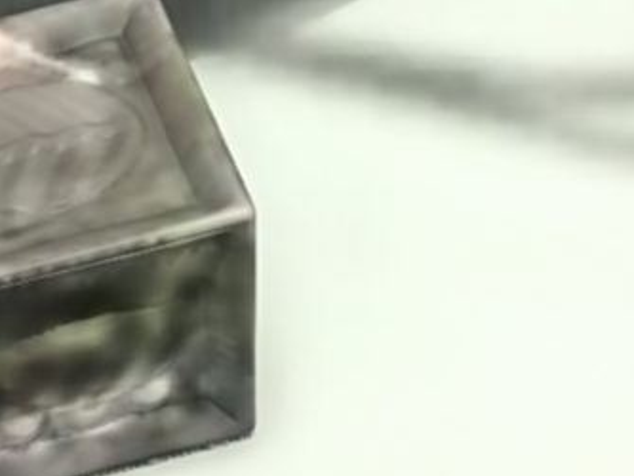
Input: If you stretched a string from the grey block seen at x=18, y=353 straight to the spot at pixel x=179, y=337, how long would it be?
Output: Roughly 0.027 meters
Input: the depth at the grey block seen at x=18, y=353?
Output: Roughly 0.832 meters
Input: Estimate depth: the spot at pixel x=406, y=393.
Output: Roughly 0.868 meters
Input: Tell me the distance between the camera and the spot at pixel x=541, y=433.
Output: Roughly 0.862 meters
